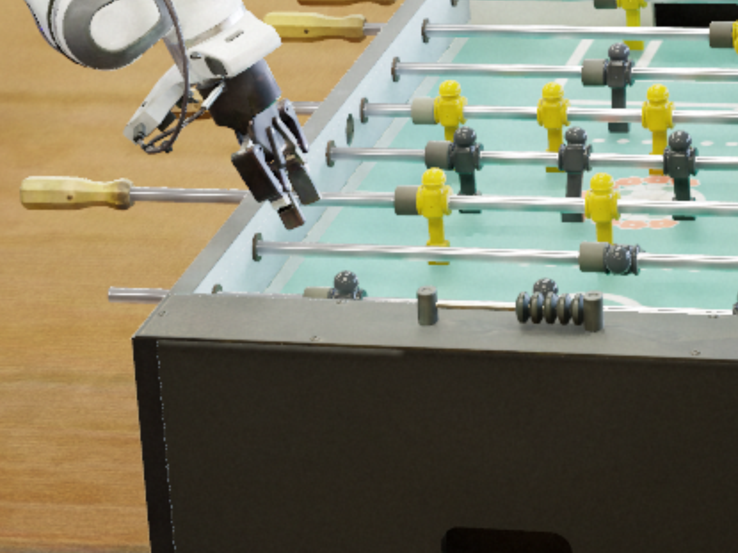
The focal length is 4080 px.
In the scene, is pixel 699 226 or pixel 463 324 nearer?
pixel 463 324

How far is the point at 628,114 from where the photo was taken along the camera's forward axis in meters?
4.602

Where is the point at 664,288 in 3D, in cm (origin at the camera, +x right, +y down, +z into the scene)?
(31.1, 1.3, 431.0)

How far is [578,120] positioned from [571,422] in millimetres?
799

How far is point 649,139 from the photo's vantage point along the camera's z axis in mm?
4759

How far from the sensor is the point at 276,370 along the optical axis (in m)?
3.947

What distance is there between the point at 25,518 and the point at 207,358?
1.779m

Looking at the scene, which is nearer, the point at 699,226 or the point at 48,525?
the point at 699,226

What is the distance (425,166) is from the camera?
14.826 feet

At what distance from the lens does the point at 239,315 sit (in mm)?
4002

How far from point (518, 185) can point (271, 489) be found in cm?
76.2

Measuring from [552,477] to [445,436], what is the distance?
4.32 inches

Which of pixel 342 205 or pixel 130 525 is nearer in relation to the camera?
pixel 342 205

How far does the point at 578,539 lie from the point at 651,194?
2.449 ft

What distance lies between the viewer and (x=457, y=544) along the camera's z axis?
407.7cm

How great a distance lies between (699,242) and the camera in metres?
4.432

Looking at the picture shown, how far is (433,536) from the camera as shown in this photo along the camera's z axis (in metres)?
3.970

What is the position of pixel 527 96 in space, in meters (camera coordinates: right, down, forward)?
(0.191, -0.217, 4.933)

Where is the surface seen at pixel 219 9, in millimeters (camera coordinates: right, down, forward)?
(-148, -264, 4034)

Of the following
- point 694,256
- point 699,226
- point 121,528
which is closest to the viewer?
point 694,256

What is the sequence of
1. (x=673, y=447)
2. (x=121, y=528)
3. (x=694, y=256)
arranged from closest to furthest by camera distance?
(x=673, y=447), (x=694, y=256), (x=121, y=528)

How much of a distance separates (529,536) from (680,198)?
56.6 centimetres

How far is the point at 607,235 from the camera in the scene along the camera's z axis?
434.2 centimetres
